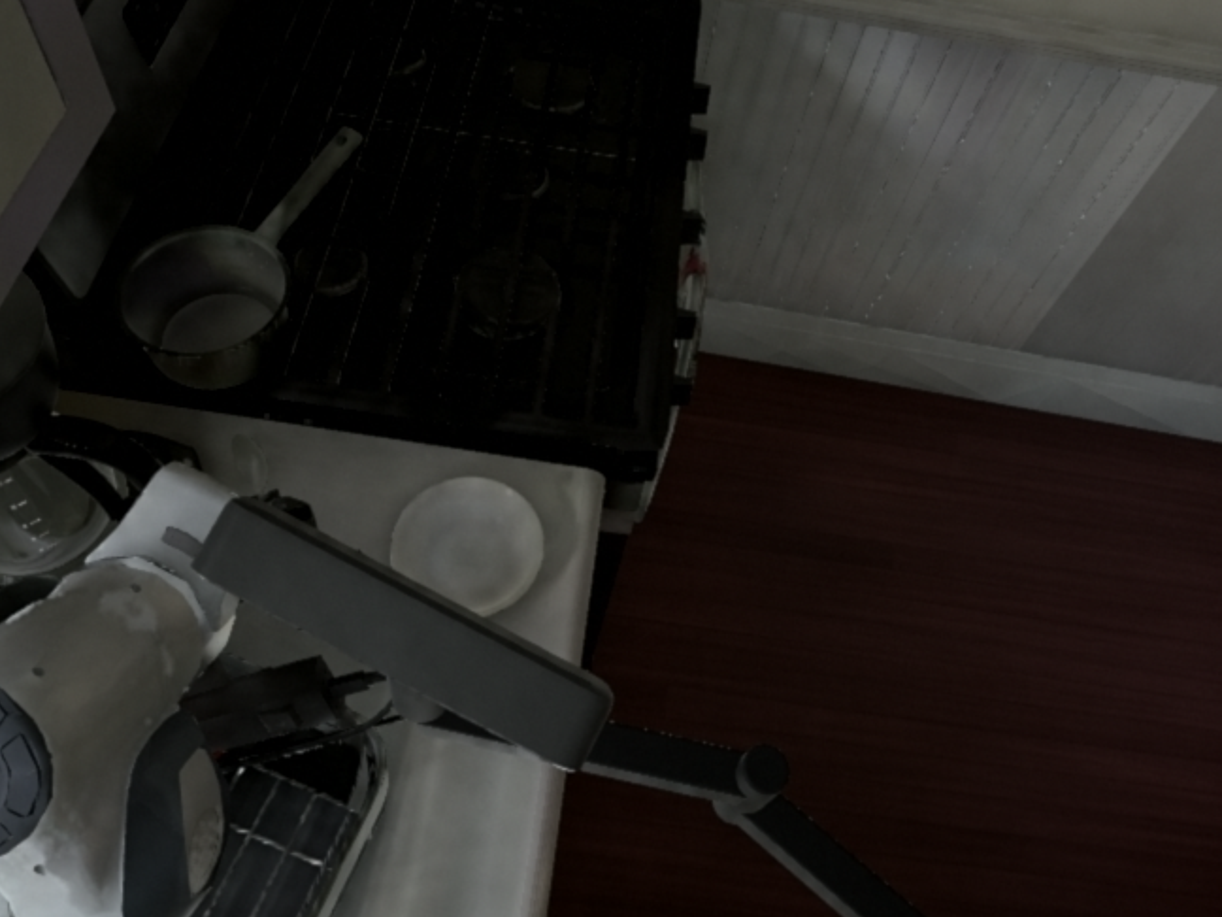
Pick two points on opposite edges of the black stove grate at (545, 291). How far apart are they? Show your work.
True size ≈ 39.1 cm
Opposite edges: (315, 255), (676, 312)
Apparent size = √((676 − 315)² + (312 − 255)²) = 365 px
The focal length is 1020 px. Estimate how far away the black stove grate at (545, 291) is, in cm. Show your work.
Depth = focal length × true size ÷ apparent size = 1020 × 39.1 ÷ 365 = 109.3 cm
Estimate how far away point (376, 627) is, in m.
0.397
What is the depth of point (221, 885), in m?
0.736
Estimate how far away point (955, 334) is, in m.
2.125
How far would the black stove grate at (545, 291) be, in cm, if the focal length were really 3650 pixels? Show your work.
Depth = focal length × true size ÷ apparent size = 3650 × 39.1 ÷ 365 = 391.0 cm
